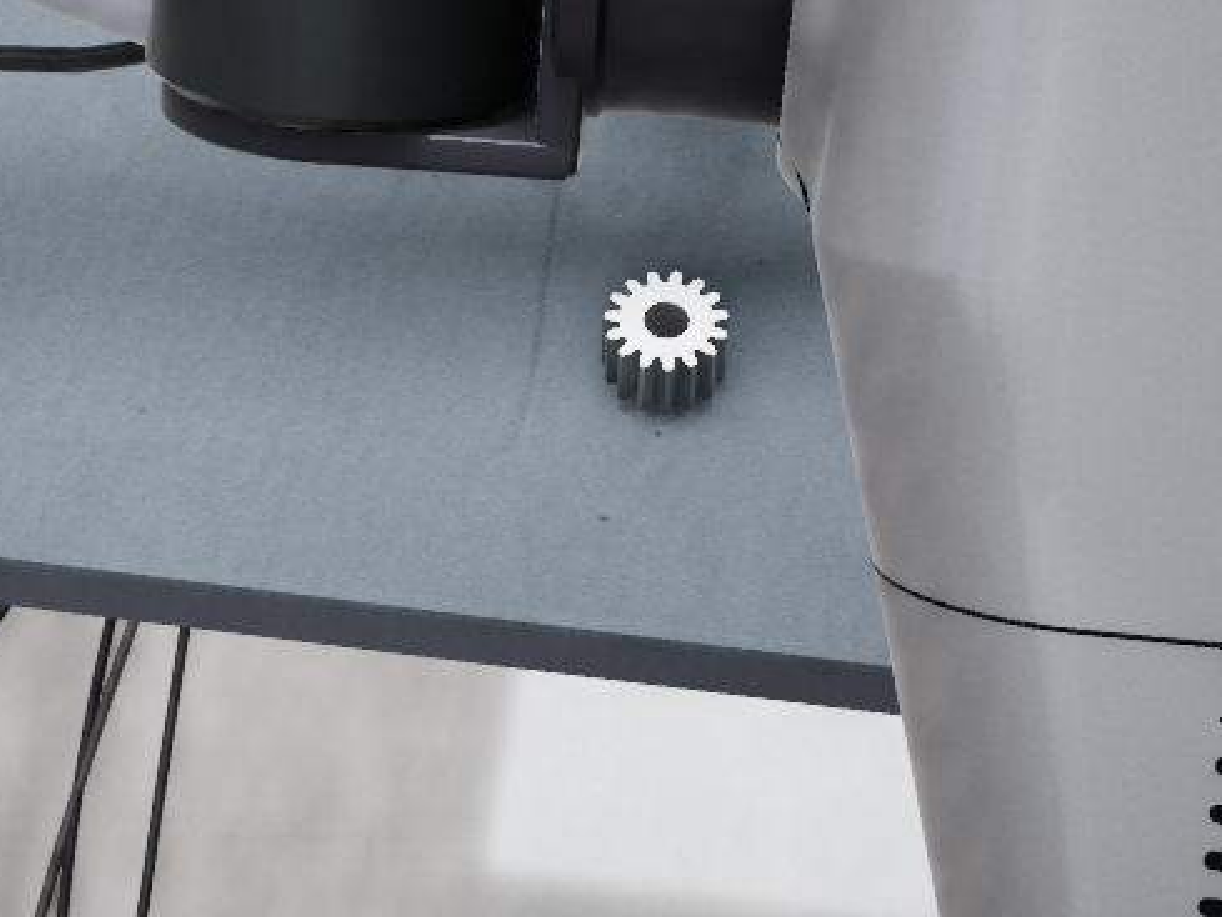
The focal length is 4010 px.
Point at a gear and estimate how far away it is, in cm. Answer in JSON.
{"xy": [653, 323], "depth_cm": 135.8}
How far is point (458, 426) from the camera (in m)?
1.353
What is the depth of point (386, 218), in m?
1.406
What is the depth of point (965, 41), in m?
0.792
